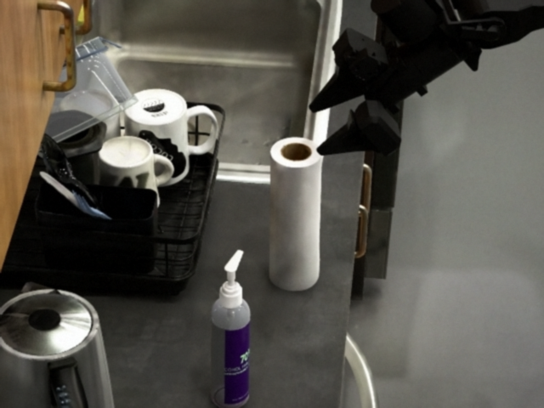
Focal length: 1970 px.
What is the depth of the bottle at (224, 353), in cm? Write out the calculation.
True span ≈ 4.6 cm
Edge pixels: (210, 353), (249, 353)
Span in the image = 249 − 210 = 39 px
Depth = focal length × true span / span in the image = 1970 × 4.6 / 39 = 232.4 cm
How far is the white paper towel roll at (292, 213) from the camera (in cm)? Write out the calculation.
True span ≈ 6.5 cm
Edge pixels: (270, 213), (320, 214)
Span in the image = √((320 − 270)² + (214 − 213)²) = 50 px
Depth = focal length × true span / span in the image = 1970 × 6.5 / 50 = 256.1 cm
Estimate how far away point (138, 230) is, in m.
2.490
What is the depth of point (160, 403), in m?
2.430
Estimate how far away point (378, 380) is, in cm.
373.3
